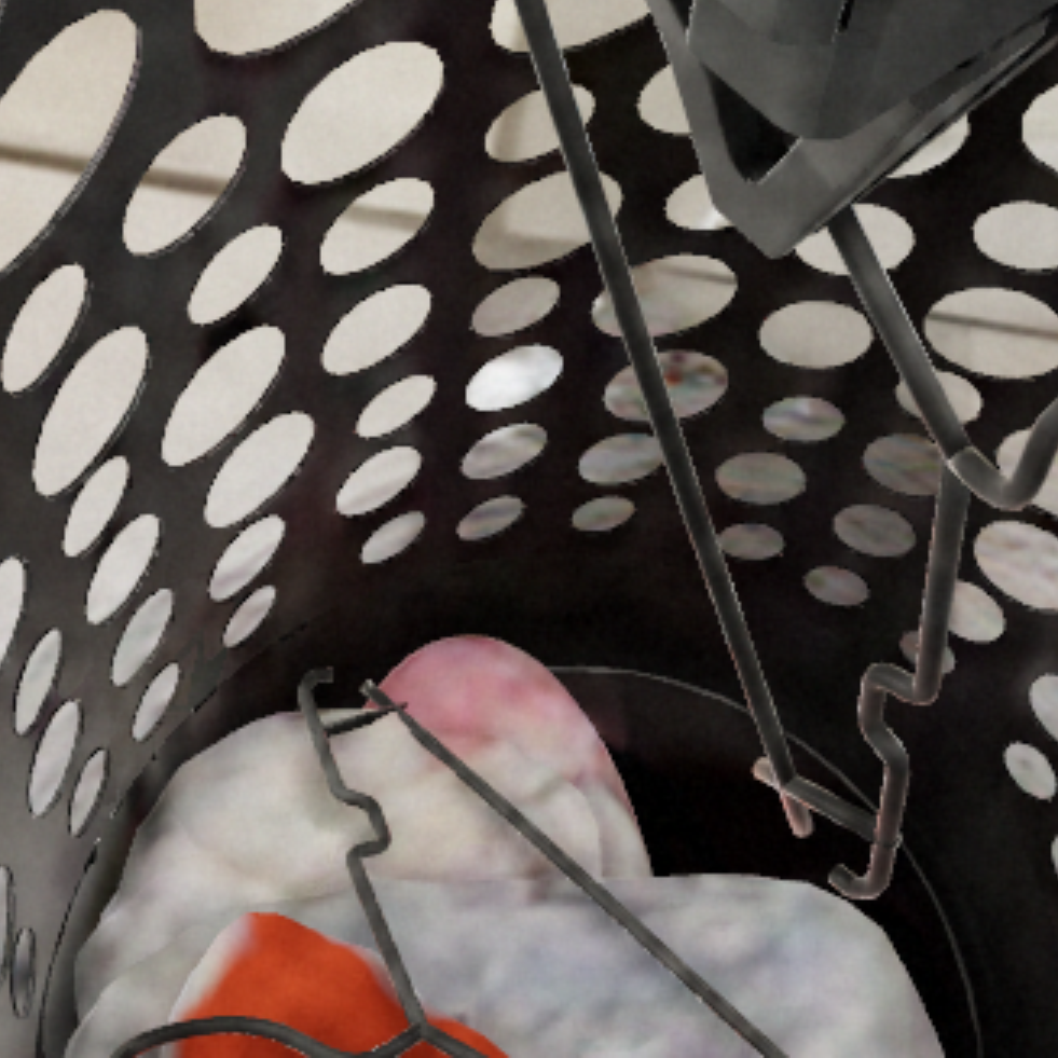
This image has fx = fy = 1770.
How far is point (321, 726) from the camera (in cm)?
53.0
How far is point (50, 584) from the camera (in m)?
0.43
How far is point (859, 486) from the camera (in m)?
0.54
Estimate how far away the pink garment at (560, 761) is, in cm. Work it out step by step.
Actual span ≈ 9.0 cm
Endpoints: (424, 647), (636, 825)
Apparent span = √((636 − 424)² + (825 − 647)²) = 277 px
Depth = focal length × actual span ÷ apparent span = 1770 × 9.0 ÷ 277 = 57.5 cm
